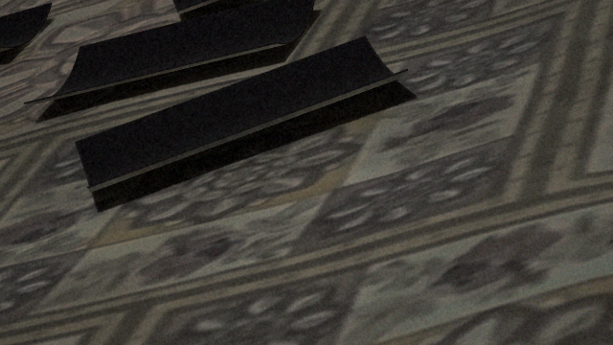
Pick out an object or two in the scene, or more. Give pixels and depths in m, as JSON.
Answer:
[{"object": "dark rectangular sheet", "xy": [19, 29], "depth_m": 0.677}]

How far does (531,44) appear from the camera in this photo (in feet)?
1.55

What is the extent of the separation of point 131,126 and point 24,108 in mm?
91

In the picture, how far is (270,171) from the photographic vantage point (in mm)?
443

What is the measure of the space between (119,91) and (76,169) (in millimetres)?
64

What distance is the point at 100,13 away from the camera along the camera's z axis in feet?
2.19

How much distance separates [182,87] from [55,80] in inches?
2.84

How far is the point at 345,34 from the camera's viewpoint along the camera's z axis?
0.55m

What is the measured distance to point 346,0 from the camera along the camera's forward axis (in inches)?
22.90

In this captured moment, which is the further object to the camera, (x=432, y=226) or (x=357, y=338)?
(x=432, y=226)

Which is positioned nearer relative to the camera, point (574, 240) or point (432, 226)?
point (574, 240)

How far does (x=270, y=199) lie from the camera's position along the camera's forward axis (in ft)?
1.38

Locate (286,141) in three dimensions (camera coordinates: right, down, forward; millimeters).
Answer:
(-5, -7, 462)

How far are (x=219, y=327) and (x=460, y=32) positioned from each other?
18.2 centimetres

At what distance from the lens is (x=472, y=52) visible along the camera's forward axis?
48.6cm

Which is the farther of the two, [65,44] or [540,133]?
[65,44]

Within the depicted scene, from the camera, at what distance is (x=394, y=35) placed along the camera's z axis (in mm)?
528

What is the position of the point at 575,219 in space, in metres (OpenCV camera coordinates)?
(0.046, 0.008, 0.334)
